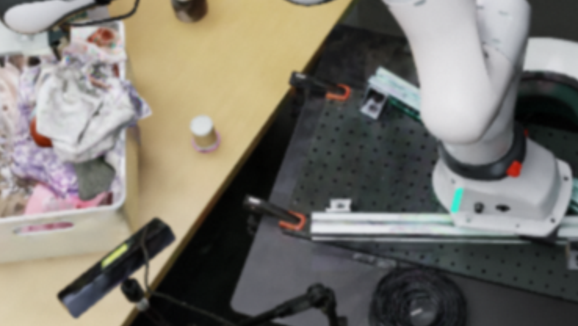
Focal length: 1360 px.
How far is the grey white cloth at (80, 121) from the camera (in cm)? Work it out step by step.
Real span ≈ 15.4 cm
Edge pixels: (34, 94), (115, 142)
Span in pixels = sqrt((115 - 34)^2 + (142 - 94)^2) = 94 px
Distance from the camera = focal length * real span / span in pixels = 1360 * 15.4 / 94 = 222.8 cm
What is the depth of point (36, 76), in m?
2.29
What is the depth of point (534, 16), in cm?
335.4
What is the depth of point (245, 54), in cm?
249.3
